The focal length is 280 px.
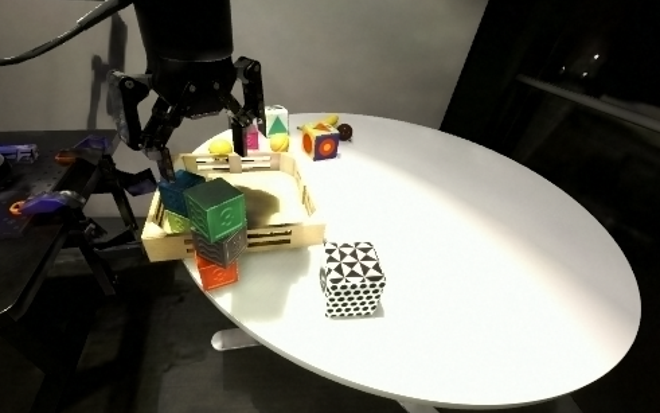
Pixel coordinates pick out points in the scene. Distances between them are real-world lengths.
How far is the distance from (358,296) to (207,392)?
0.841 m

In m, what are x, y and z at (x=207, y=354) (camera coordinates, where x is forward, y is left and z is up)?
(0.962, 0.459, -0.548)

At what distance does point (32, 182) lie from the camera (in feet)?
1.565

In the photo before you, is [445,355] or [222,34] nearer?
[222,34]

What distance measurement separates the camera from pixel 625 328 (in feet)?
1.553

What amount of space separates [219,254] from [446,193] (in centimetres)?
57.6

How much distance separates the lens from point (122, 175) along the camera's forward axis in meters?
0.636

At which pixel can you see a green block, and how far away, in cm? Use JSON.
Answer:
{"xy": [209, 210], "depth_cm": 30.2}

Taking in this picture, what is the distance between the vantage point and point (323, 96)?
4.275 feet

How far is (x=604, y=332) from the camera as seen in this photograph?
46.0cm

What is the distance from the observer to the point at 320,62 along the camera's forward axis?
1220 mm

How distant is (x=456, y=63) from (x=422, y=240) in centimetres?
110.8

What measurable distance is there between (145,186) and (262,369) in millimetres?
739

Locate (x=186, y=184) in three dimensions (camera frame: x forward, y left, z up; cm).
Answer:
(42.1, 23.2, 3.3)

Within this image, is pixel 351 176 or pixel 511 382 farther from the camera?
pixel 351 176

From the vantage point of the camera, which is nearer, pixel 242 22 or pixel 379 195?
pixel 379 195

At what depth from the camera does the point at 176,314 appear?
1060mm

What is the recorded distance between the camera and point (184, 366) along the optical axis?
915mm

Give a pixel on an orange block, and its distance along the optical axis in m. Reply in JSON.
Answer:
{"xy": [206, 272], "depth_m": 0.373}
